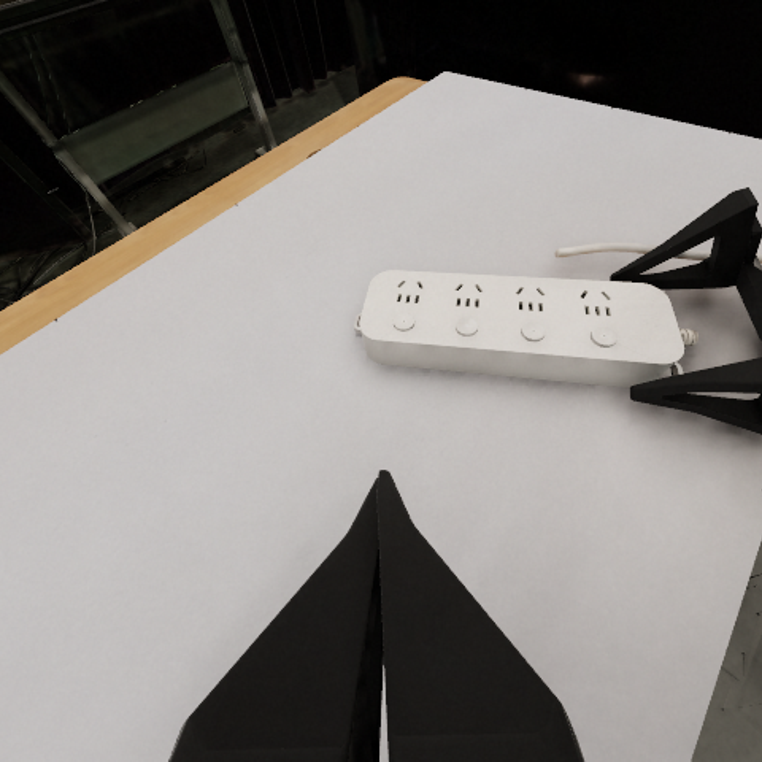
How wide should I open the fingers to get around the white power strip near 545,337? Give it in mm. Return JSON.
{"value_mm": 72}
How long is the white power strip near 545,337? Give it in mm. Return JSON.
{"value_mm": 225}
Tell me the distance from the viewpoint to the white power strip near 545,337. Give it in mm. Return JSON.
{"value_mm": 216}
